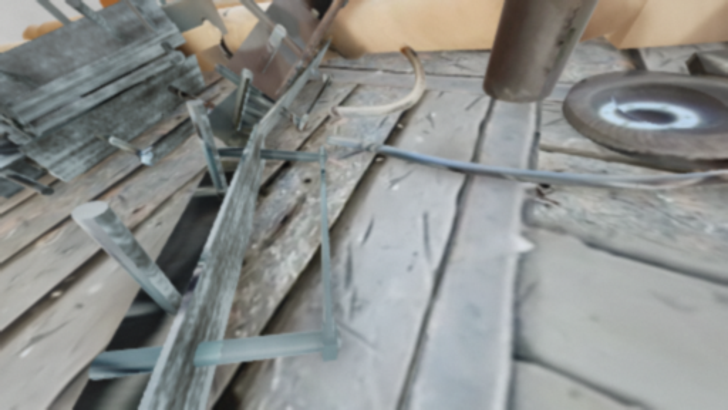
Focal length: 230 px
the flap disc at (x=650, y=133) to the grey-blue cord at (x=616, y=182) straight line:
2.1 inches
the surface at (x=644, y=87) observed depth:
7.1 inches
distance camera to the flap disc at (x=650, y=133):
5.9 inches
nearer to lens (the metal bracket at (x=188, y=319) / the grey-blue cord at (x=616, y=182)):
the metal bracket
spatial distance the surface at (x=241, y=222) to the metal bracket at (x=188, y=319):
2.6 inches
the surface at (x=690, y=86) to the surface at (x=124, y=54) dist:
17.8 inches
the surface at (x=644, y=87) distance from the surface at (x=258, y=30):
12.8 inches
